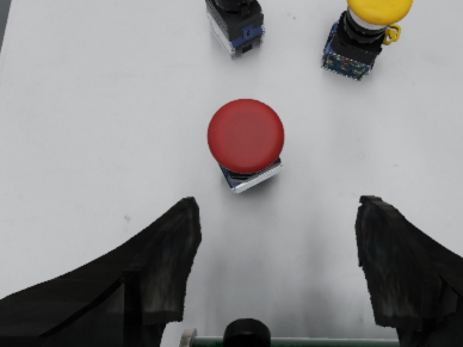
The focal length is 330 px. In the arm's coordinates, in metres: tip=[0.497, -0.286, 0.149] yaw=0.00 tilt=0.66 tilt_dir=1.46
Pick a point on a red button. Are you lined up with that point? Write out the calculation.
Red button: pixel (241, 140)
Going straight down, the gripper lands at: (268, 225)
Gap right in the picture ≈ -0.017 m
Gap up in the picture ≈ 0.037 m
Picture right, in the arm's axes = (cos(yaw), sin(yaw)) = (cos(0.00), sin(0.00)) = (1.000, 0.000)
Picture up, in the arm's axes = (-sin(yaw), cos(yaw)) = (0.000, 1.000)
Move = gap right × picture right + gap up × picture up = -0.017 × (1.000, 0.000) + 0.037 × (0.000, 1.000) = (-0.017, 0.037) m
Goal = tip + move = (0.497, -0.286) + (-0.017, 0.037) = (0.480, -0.249) m
Length of the move = √((-0.017)² + 0.037²) = 0.041 m
Lined up (within 0.02 m)? 0.041 ≥ 0.02, so no
